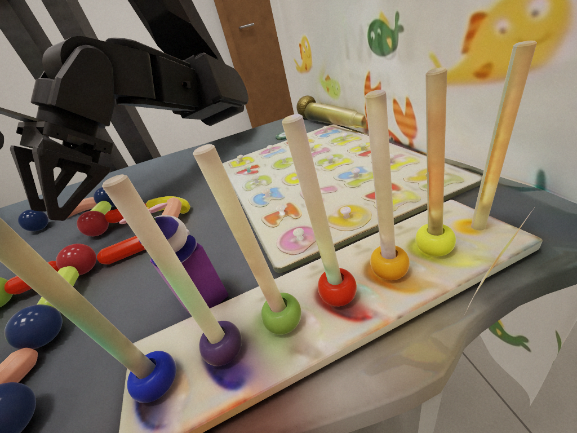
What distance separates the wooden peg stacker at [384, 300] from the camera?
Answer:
18.0 cm
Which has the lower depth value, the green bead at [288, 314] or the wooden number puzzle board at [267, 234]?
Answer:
the green bead
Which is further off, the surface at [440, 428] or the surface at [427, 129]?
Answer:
the surface at [440, 428]
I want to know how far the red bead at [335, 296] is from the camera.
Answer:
17.5 cm
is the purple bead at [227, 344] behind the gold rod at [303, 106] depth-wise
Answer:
no
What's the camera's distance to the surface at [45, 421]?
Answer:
17.6 cm
